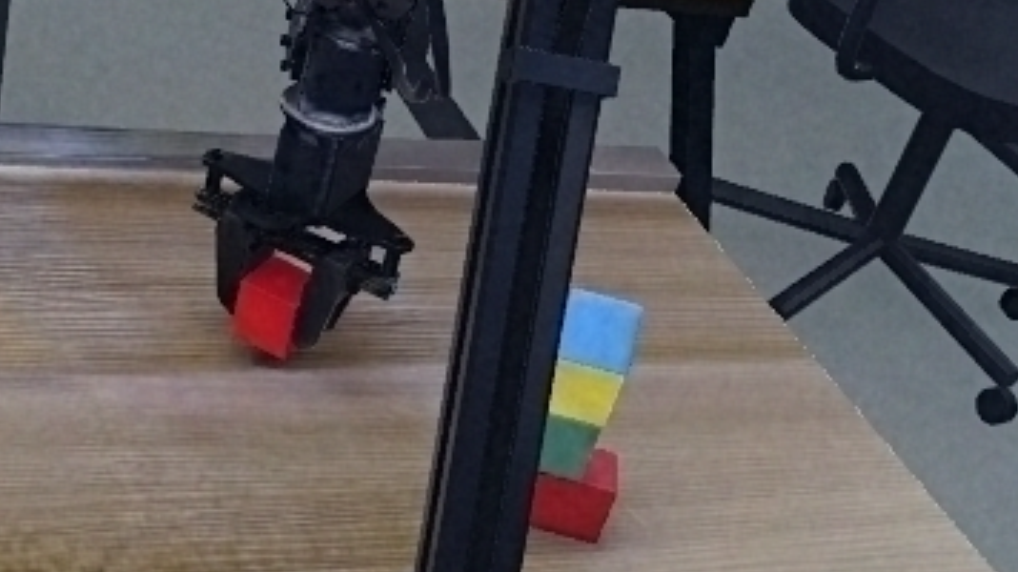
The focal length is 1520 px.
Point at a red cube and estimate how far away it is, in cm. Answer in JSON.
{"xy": [253, 324], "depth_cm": 68.6}
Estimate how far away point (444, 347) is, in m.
0.746
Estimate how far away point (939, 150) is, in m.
2.273
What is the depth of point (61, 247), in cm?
73.2
